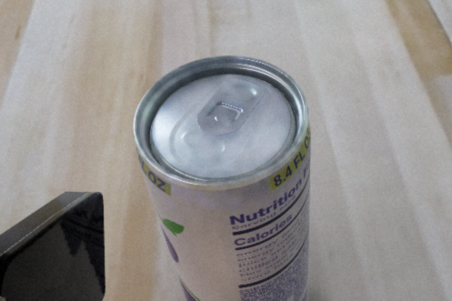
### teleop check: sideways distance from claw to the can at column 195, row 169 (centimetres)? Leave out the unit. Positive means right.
-3.3

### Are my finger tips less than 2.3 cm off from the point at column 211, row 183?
no

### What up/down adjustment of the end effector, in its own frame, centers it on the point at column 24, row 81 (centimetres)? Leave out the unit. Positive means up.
1.2

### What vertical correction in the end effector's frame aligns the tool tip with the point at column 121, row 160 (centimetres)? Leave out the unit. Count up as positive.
-3.0

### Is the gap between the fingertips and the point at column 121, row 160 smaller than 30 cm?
yes

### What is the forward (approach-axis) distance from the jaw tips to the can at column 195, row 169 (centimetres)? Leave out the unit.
3.1

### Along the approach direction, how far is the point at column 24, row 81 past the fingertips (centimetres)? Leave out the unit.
24.6

